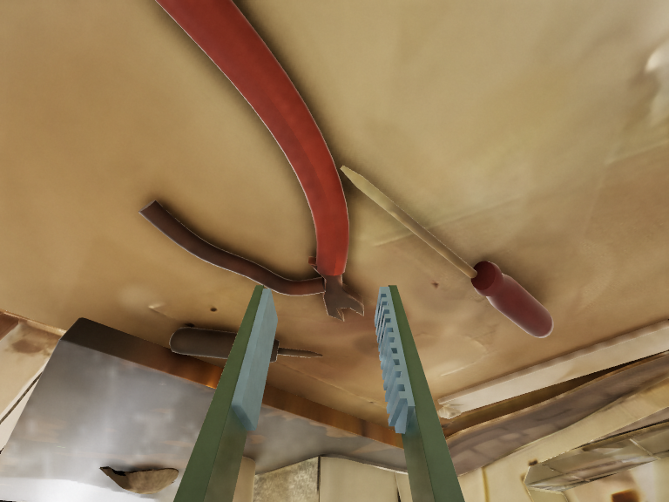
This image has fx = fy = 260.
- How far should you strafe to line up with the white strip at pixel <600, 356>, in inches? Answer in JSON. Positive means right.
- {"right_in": 10.1}
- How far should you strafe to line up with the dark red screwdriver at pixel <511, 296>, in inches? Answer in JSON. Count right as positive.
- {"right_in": 4.6}
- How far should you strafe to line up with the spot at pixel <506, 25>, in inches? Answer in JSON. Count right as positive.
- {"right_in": 2.7}
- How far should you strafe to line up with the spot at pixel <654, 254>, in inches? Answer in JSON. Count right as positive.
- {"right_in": 8.5}
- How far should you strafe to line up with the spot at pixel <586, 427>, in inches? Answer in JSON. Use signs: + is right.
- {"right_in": 11.2}
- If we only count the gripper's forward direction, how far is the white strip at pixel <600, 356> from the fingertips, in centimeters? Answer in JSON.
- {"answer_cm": 5.1}
